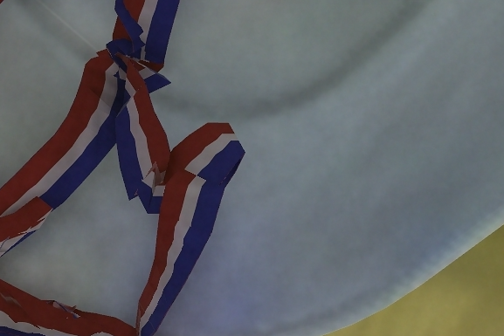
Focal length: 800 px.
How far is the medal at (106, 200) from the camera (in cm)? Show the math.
Real span ≈ 3.0 cm
Endpoints: (28, 160), (202, 250)
Span in pixels = √((202 - 28)² + (250 - 160)²) = 196 px
Distance = focal length · real span / span in pixels = 800 · 3.0 / 196 = 12.2 cm
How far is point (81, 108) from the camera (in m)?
0.12
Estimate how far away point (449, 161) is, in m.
0.13
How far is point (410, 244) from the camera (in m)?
0.12
